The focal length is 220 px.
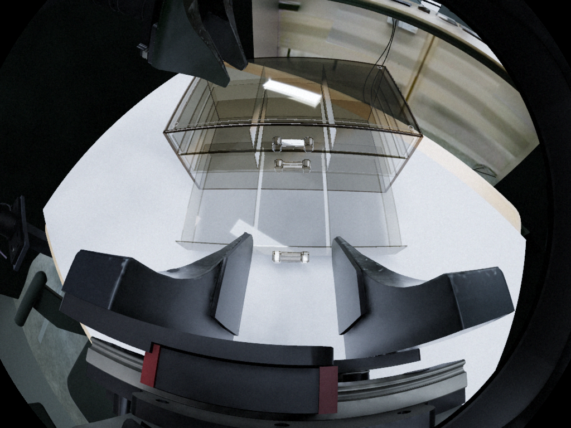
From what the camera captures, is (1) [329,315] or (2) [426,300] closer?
(2) [426,300]

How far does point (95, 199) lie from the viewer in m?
0.267

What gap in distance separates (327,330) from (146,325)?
0.669 feet

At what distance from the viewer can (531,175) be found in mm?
584

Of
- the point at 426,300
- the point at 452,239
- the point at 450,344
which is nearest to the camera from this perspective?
the point at 426,300

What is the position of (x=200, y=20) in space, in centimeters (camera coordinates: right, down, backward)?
(-7.0, -16.0, -12.3)

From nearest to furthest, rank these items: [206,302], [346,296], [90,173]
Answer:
1. [206,302]
2. [346,296]
3. [90,173]

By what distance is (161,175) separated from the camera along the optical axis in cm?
27.9

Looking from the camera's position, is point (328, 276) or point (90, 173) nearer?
point (328, 276)

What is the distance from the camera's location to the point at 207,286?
7.8 cm

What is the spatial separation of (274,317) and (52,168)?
5.360ft

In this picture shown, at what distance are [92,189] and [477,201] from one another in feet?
2.075

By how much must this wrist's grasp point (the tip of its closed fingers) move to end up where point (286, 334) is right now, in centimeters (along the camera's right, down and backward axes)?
(-0.3, 10.6, -5.1)

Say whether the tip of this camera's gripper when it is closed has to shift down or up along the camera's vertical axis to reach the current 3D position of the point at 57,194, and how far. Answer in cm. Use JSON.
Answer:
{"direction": "up", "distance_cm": 5.3}

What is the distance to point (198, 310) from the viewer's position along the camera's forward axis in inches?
2.73

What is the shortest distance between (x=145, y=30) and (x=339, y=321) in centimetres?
27.4

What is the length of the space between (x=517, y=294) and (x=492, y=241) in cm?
10.3

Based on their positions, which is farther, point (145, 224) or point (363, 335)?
point (145, 224)

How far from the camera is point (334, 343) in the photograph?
0.190 meters

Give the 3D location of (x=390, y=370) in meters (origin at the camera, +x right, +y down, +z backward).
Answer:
(0.109, 0.164, -0.172)

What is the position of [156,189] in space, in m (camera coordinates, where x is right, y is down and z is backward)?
(-0.179, -0.034, -0.269)

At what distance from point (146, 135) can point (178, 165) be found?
12.0cm

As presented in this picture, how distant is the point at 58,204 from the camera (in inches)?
10.57

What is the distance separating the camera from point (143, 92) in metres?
1.110

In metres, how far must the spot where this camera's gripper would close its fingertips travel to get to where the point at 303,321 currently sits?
0.110

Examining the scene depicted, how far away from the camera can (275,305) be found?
0.208 metres

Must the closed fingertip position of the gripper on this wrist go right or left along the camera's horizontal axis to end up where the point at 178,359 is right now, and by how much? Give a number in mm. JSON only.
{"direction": "left", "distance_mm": 21}
